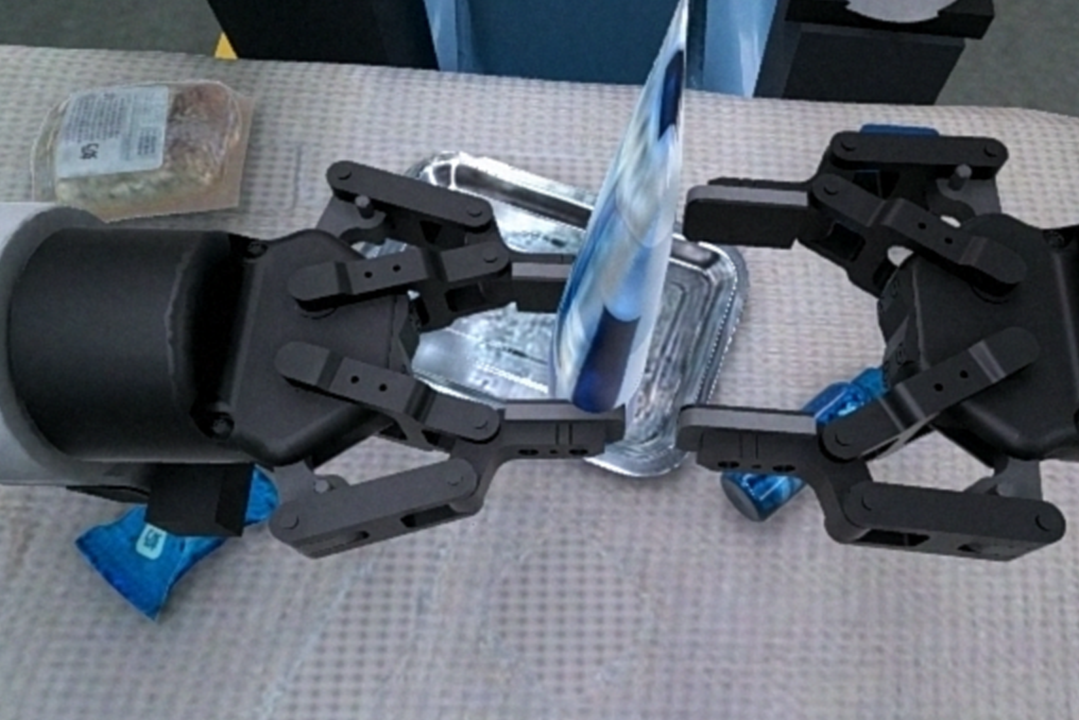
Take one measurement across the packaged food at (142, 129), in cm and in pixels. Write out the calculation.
Real size ≈ 9.5 cm
Endpoints: (137, 83), (152, 215)
Size in pixels = sqrt((152 - 137)^2 + (215 - 83)^2) = 133 px
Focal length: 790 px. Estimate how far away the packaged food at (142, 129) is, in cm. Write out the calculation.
Depth = focal length * real size / size in pixels = 790 * 9.5 / 133 = 56.4 cm
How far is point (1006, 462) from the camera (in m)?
0.229
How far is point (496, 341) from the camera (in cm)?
53.4
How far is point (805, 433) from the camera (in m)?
0.220
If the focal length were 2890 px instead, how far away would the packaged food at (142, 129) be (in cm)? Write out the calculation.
Depth = focal length * real size / size in pixels = 2890 * 9.5 / 133 = 206.4 cm
